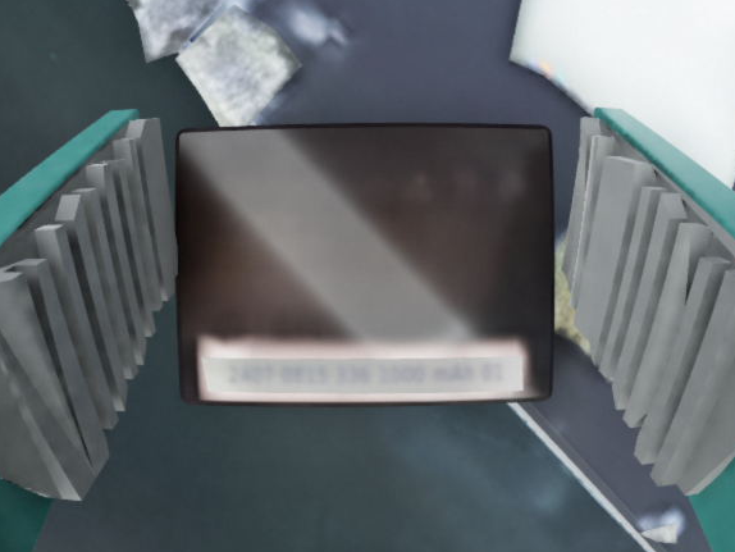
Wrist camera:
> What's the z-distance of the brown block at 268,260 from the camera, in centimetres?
9 centimetres
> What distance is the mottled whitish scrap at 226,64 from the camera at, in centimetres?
12 centimetres
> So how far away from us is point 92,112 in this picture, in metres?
0.14 metres
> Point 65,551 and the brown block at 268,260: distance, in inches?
5 inches
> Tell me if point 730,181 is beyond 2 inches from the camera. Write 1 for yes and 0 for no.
1
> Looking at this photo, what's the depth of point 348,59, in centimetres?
12 centimetres
